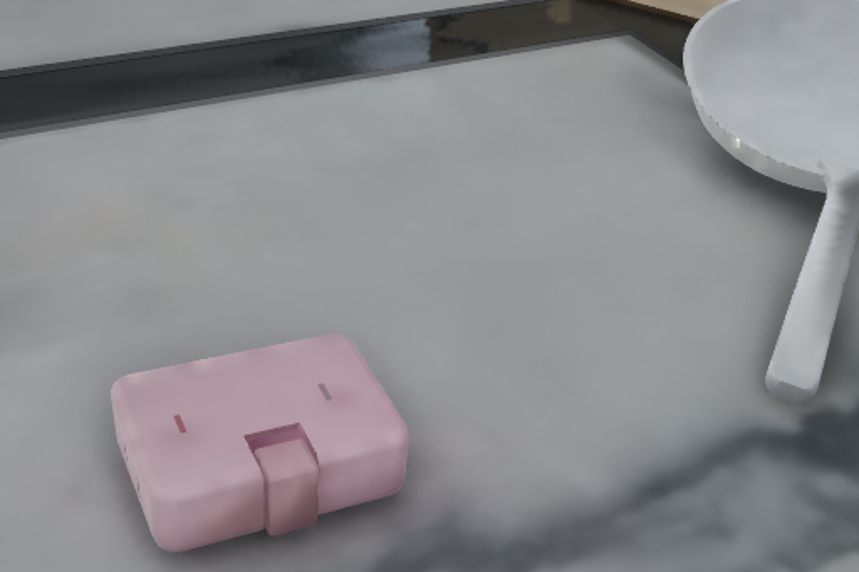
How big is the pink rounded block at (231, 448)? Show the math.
Physical span ≈ 6.6 cm
Edge pixels: (127, 469), (399, 415)
Span in the image = √((399 − 127)² + (469 − 415)²) = 277 px
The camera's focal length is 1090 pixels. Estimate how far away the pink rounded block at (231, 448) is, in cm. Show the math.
Depth = focal length × physical span ÷ span in the image = 1090 × 6.6 ÷ 277 = 26.0 cm
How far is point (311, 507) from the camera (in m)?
0.265
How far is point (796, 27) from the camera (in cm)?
46.9
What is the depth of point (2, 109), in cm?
40.6
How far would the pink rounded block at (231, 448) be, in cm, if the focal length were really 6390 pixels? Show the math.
Depth = focal length × physical span ÷ span in the image = 6390 × 6.6 ÷ 277 = 152.3 cm
